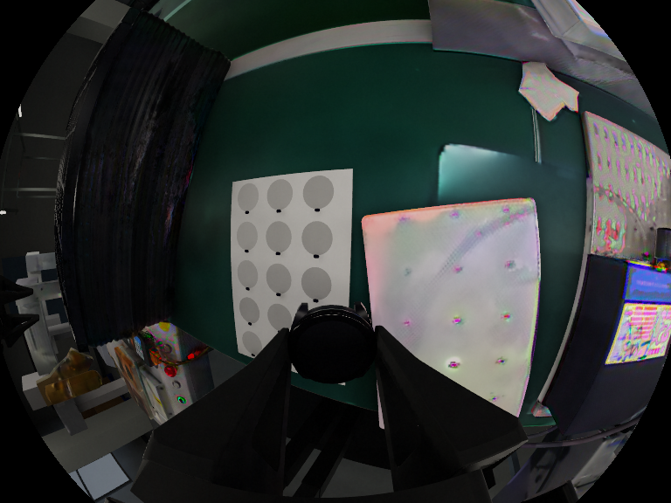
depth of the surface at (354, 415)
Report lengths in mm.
655 mm
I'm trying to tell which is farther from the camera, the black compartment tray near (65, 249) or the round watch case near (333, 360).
the black compartment tray
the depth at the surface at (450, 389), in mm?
51 mm
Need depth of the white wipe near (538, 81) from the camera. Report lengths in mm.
132 mm
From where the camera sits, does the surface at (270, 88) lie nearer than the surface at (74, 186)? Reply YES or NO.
NO
